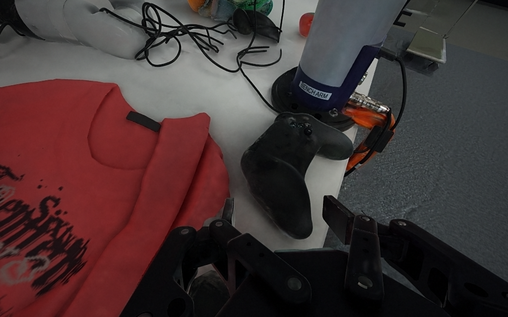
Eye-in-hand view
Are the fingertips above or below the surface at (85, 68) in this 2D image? below
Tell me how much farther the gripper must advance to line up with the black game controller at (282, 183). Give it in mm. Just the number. 12
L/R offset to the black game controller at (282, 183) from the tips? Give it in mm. 8 right
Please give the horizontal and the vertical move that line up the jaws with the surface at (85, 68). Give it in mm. 306 left, 160 up
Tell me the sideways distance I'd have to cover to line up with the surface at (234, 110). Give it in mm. 42 left
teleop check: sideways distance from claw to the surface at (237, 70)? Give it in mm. 37 left
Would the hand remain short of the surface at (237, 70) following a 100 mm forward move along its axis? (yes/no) yes
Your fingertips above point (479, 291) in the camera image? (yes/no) yes
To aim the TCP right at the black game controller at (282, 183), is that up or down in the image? up
